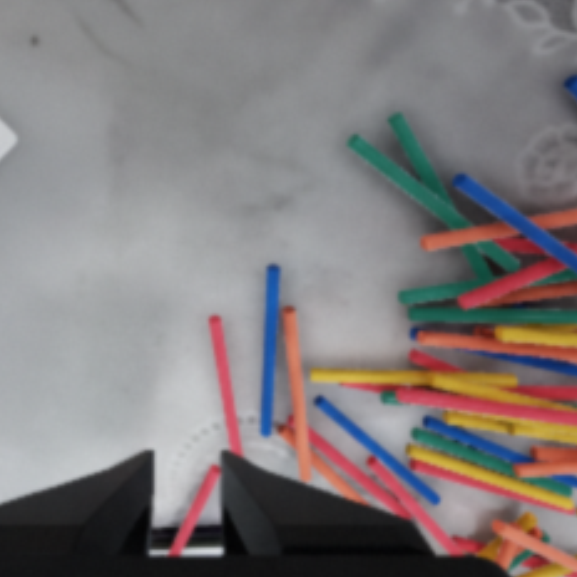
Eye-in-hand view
sensor-to-blue stick seen at [269, 366] distance (centimeters): 19.3
sensor-to-red stick seen at [232, 431] distance (centimeters): 20.6
sensor-to-point at [33, 217] distance (centimeters): 15.2
sensor-to-point at [545, 381] distance (centimeters): 22.4
